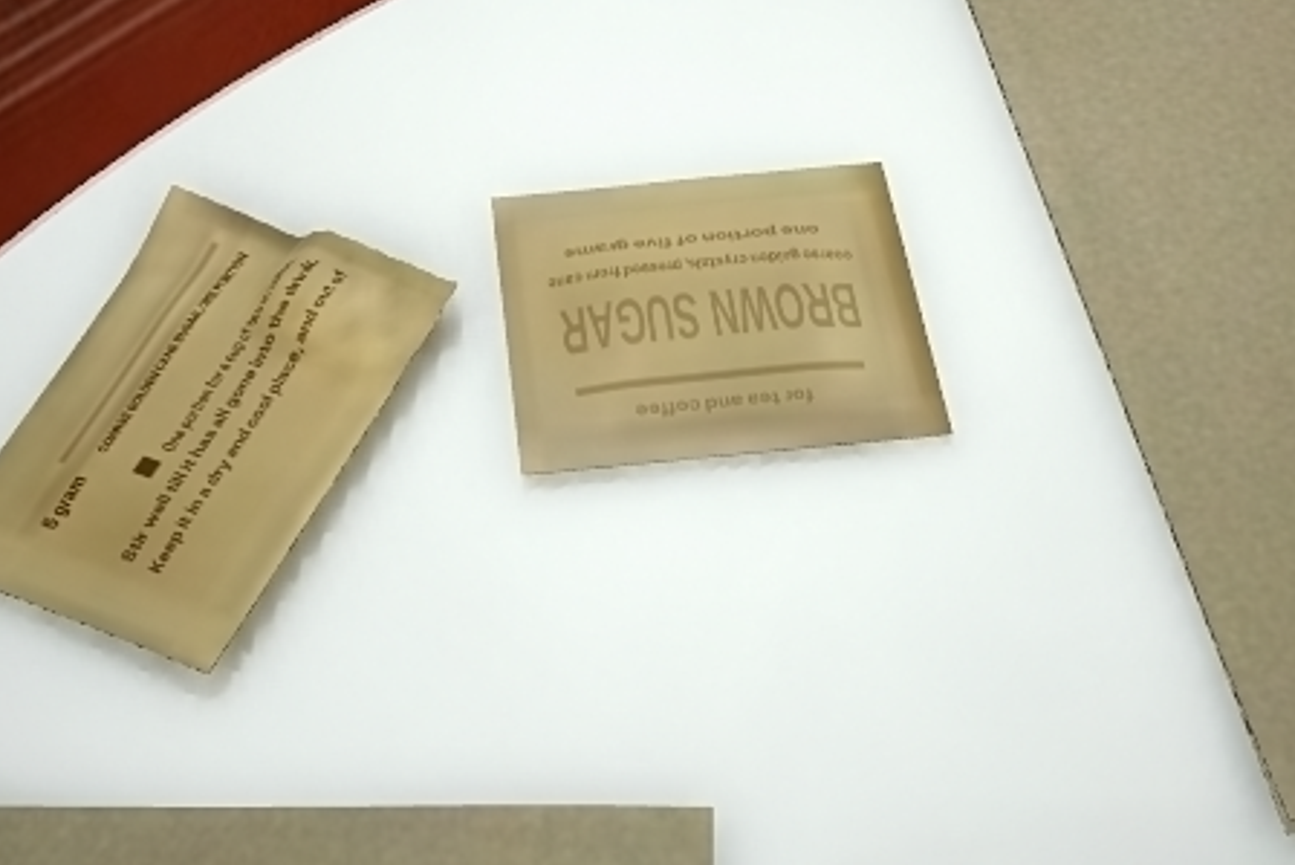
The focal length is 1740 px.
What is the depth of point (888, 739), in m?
0.229
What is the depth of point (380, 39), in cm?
29.2
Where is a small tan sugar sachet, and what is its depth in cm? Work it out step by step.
Position in the image: (802, 270)
Edges: (506, 336), (915, 297)
Span in the image = √((915 − 506)² + (336 − 297)²) = 411 px
Physical span ≈ 6.1 cm
Distance = focal length × physical span / span in the image = 1740 × 6.1 / 411 = 25.8 cm
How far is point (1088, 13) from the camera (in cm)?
28.6
